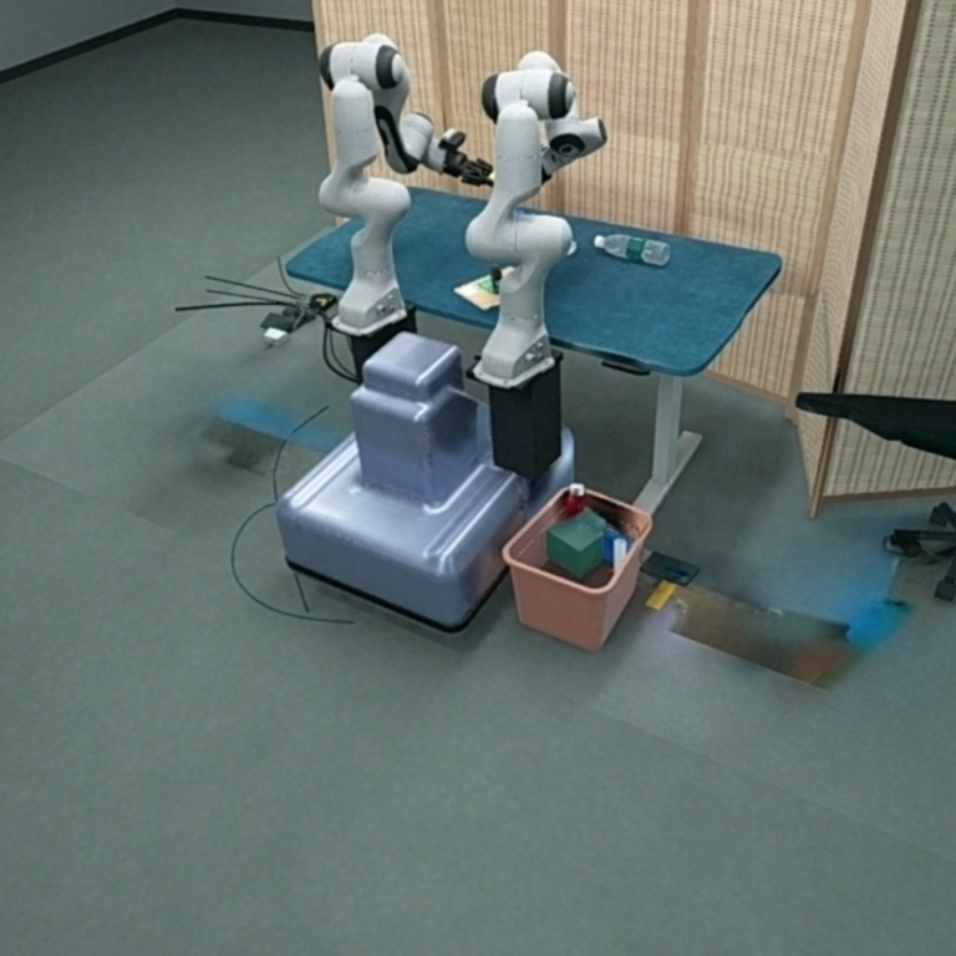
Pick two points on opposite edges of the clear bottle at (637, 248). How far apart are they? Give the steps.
Physical size ~ 21.9 cm
Edges: (600, 241), (669, 255)
Apparent size = sqrt((669 - 600)**2 + (255 - 241)**2) = 70 px
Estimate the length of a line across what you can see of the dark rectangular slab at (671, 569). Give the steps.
Physical size ~ 15.3 cm
Edges: (645, 560), (693, 577)
Apparent size = sqrt((693 - 645)**2 + (577 - 560)**2) = 51 px
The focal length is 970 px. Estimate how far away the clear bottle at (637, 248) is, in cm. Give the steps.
Depth = focal length * physical size / apparent size = 970 * 21.9 / 70 = 303.5 cm
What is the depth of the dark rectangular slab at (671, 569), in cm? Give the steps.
Depth = focal length * physical size / apparent size = 970 * 15.3 / 51 = 291.0 cm
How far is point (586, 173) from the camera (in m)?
3.41
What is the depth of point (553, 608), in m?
2.65
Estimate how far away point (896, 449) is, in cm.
290.0
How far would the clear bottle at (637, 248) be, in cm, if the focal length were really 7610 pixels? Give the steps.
Depth = focal length * physical size / apparent size = 7610 * 21.9 / 70 = 2380.8 cm
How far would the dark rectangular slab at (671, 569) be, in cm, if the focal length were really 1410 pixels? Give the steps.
Depth = focal length * physical size / apparent size = 1410 * 15.3 / 51 = 423.0 cm
